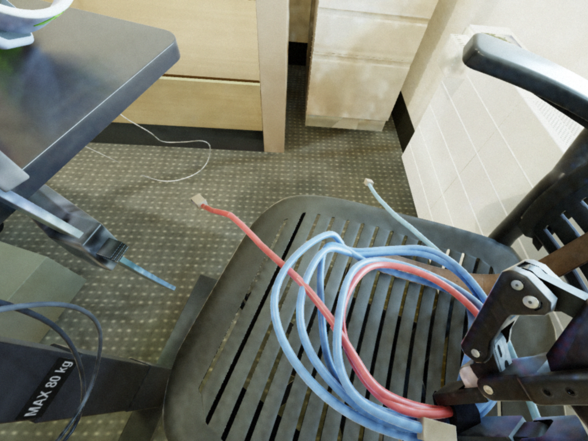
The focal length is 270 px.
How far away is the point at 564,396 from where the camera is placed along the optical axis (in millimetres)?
111

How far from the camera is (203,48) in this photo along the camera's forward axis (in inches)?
33.19

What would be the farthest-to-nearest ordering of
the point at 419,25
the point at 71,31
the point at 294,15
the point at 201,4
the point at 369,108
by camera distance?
the point at 294,15
the point at 369,108
the point at 419,25
the point at 201,4
the point at 71,31

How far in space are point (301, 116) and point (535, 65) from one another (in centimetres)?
118.0

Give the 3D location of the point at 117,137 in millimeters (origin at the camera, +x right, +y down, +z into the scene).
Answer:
(-749, -352, 1156)

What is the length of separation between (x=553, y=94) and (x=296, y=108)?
124.0cm

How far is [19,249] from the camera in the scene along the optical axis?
2.371 ft

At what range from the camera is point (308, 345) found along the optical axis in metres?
0.172

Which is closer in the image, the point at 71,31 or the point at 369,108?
the point at 71,31

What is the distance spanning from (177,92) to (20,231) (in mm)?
723

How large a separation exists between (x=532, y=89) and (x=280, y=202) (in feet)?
1.169

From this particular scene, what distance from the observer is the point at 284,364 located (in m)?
0.352

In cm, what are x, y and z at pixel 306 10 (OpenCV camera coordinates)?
(6.6, -109.3, 138.9)

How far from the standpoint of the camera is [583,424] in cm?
11.2

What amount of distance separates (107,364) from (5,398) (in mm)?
135

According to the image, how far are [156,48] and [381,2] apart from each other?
947mm

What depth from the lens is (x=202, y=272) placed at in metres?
0.899

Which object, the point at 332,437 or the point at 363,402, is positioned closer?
the point at 363,402

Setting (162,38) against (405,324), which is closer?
(162,38)

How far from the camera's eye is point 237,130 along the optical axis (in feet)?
3.651

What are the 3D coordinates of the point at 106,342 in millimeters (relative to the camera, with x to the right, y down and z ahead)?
(-534, 348, 775)

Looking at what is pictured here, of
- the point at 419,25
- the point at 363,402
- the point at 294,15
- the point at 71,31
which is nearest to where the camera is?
the point at 363,402

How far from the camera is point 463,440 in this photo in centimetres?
15.8
